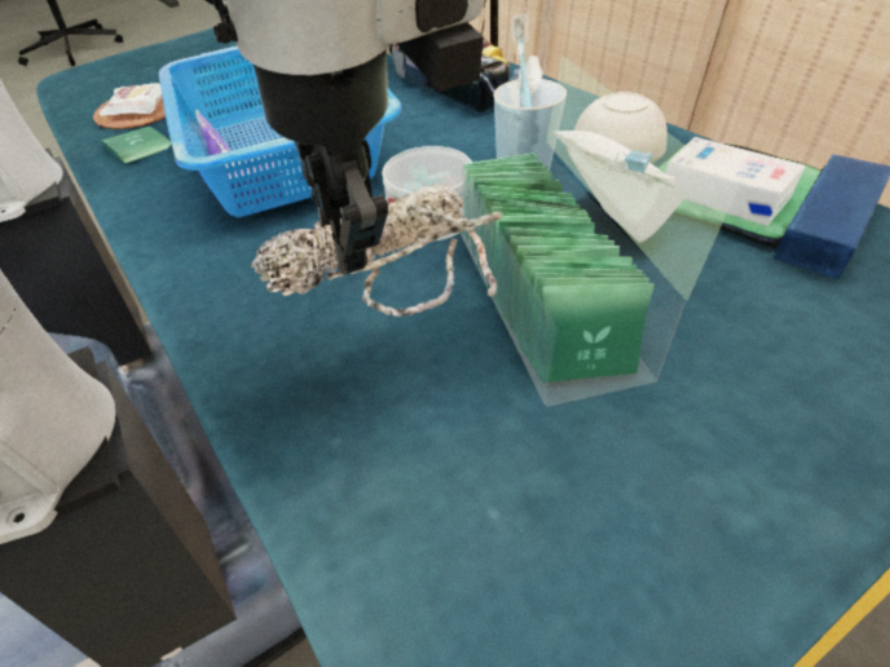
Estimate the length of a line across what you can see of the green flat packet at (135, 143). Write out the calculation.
Real size ≈ 8.2 cm
Edge pixels: (111, 152), (162, 135)
Size in the image = √((162 − 111)² + (152 − 135)²) = 54 px
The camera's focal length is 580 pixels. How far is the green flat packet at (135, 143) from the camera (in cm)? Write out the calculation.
Depth = focal length × real size ÷ size in the image = 580 × 8.2 ÷ 54 = 88.1 cm
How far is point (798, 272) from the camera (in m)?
0.559
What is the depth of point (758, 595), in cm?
36.1
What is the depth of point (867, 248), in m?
0.572
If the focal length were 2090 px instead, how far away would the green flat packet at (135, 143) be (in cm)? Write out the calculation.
Depth = focal length × real size ÷ size in the image = 2090 × 8.2 ÷ 54 = 317.4 cm
